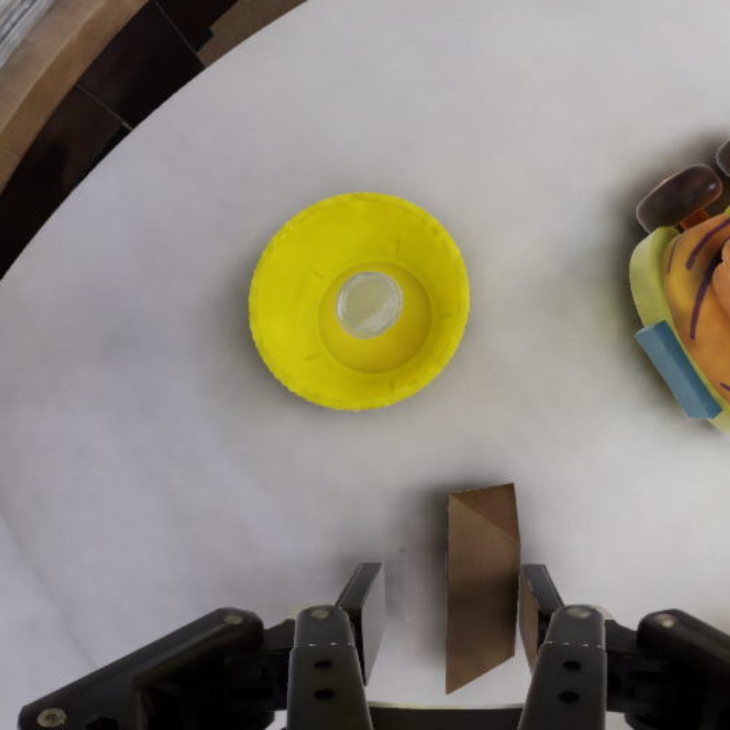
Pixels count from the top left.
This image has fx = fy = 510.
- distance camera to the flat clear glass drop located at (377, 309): 5.8 inches
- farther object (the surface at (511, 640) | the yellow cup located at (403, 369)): the yellow cup located at (403, 369)
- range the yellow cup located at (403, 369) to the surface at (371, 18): 5.6 inches
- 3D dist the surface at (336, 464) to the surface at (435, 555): 1.7 inches
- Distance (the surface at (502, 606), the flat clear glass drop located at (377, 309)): 3.7 inches
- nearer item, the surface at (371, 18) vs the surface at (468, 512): the surface at (468, 512)
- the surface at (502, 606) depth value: 5.1 inches
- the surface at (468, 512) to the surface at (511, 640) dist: 1.7 inches
